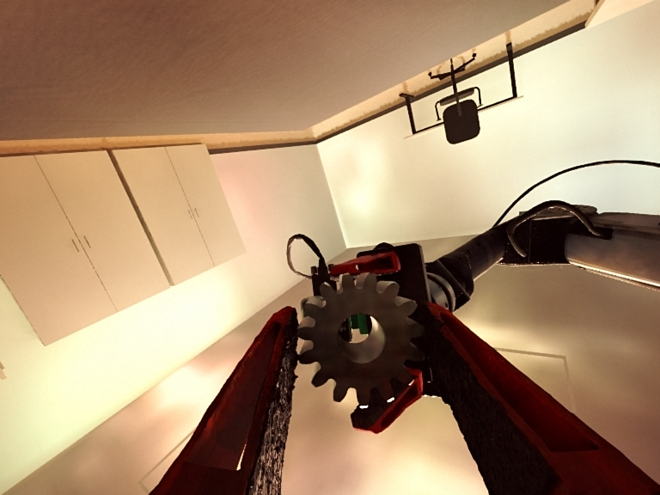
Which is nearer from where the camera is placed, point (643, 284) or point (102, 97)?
point (643, 284)

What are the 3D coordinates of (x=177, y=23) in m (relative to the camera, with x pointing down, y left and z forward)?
(-0.248, 0.169, 0.293)

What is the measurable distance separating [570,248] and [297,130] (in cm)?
86.3

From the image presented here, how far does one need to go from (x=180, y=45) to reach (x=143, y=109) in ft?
0.64

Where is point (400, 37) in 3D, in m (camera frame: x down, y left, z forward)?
(-0.387, -0.131, 0.488)

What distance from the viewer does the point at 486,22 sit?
0.54 meters

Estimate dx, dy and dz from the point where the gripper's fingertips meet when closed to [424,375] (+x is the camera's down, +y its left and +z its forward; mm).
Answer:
(61, -56, 87)

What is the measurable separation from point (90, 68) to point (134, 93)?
0.09 m

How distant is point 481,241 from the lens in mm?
397

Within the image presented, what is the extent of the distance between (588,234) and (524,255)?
80 millimetres

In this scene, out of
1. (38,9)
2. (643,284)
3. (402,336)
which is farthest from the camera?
(643,284)

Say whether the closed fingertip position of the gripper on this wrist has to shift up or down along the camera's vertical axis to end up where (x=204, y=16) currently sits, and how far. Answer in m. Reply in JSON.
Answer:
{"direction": "up", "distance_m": 0.286}

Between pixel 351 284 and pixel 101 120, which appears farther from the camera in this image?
pixel 101 120

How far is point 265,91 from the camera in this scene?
545 mm

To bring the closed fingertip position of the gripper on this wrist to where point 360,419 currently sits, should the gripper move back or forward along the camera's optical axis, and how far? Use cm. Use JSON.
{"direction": "forward", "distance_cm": 2.9}

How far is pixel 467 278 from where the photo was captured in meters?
0.33

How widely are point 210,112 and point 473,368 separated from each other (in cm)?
65.9

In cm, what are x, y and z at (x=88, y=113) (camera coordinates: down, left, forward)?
(-21.4, 38.3, 42.2)

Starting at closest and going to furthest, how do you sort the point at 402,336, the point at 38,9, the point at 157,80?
the point at 402,336 < the point at 38,9 < the point at 157,80

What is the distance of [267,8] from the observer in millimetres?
312

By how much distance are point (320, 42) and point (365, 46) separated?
4.23 inches

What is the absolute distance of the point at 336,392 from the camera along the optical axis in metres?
0.08

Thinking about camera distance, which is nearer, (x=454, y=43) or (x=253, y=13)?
(x=253, y=13)

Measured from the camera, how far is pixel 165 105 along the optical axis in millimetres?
473

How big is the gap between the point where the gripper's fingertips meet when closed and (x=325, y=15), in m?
0.43

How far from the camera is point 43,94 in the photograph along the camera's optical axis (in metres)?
0.34

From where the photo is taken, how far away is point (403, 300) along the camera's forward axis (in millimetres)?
91
